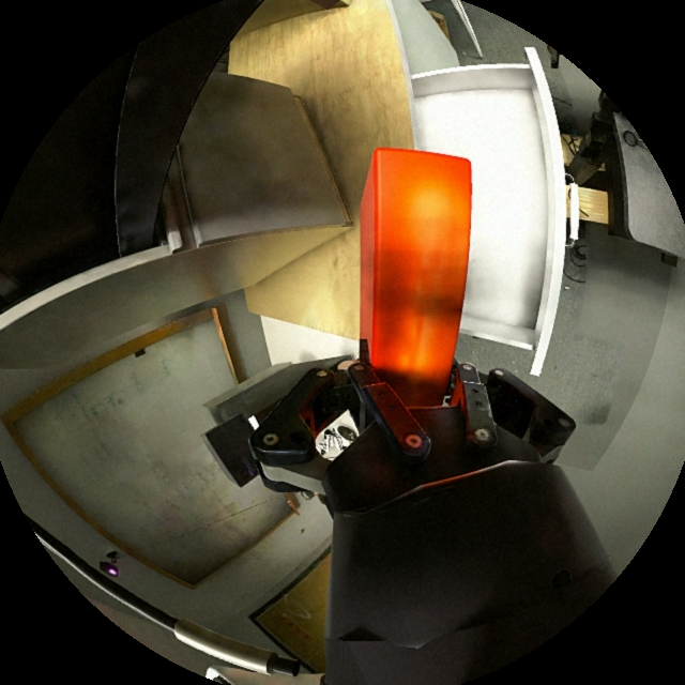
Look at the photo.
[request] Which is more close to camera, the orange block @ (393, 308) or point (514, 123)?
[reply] The orange block @ (393, 308).
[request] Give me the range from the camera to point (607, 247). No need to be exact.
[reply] 59 centimetres.
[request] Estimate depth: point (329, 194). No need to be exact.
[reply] 39 centimetres.
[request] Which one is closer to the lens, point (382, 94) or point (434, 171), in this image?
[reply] Point (434, 171).
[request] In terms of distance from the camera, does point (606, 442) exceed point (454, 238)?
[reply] Yes.
